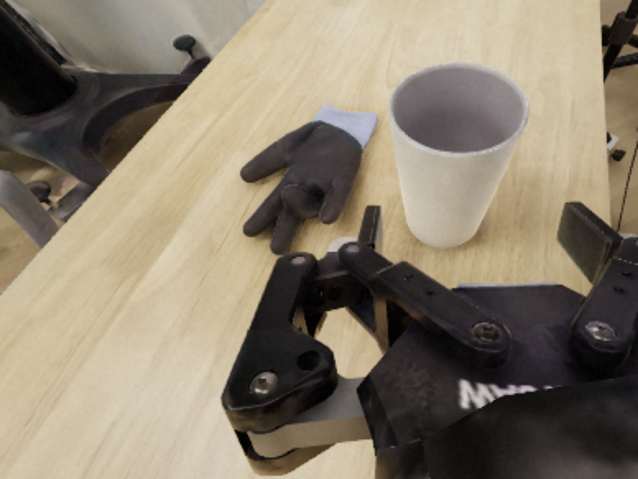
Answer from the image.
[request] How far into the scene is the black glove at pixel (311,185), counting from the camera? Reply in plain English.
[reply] The black glove at pixel (311,185) has a depth from the camera of 331 millimetres.
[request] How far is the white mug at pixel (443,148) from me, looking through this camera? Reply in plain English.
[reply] From the viewpoint of this photo, the white mug at pixel (443,148) is 258 millimetres away.
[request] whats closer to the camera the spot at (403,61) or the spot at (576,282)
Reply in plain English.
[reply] Out of the spot at (403,61) and the spot at (576,282), closest to the camera is the spot at (576,282).
